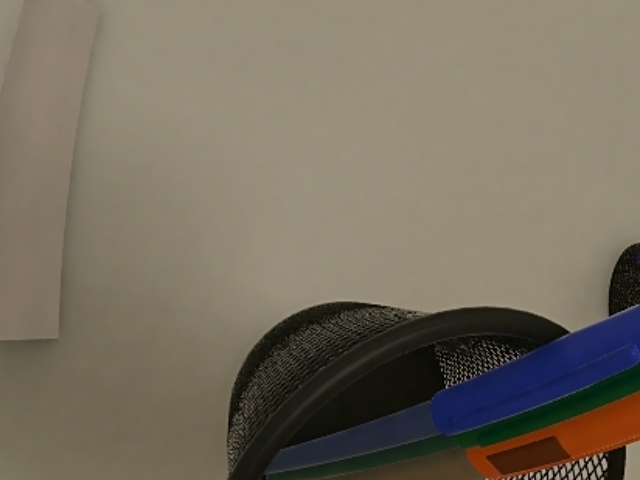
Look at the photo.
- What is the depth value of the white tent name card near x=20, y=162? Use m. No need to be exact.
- ~0.18 metres.
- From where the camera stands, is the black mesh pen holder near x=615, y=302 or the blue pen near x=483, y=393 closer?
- The blue pen.
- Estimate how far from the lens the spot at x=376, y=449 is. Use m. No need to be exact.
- ~0.10 metres.
